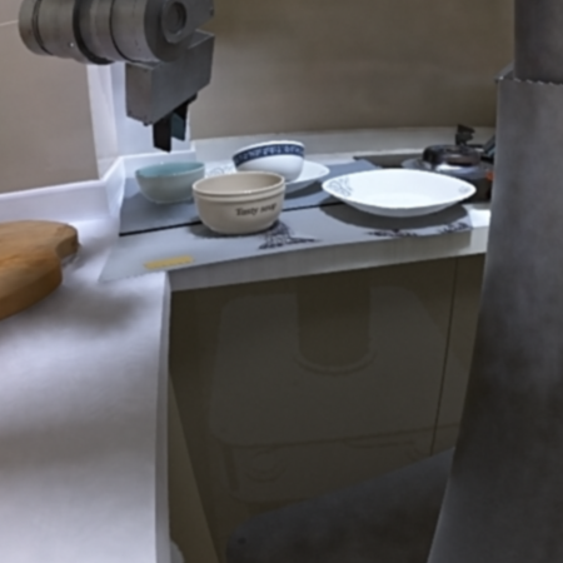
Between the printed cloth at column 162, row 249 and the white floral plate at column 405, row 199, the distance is 37 cm.
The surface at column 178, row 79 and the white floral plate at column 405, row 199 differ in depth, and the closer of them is the surface at column 178, row 79.
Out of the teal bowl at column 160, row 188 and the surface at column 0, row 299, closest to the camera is the surface at column 0, row 299.
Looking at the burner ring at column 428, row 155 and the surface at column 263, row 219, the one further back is the burner ring at column 428, row 155.
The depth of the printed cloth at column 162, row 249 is 60 cm.
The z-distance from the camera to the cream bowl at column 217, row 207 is 60 cm.
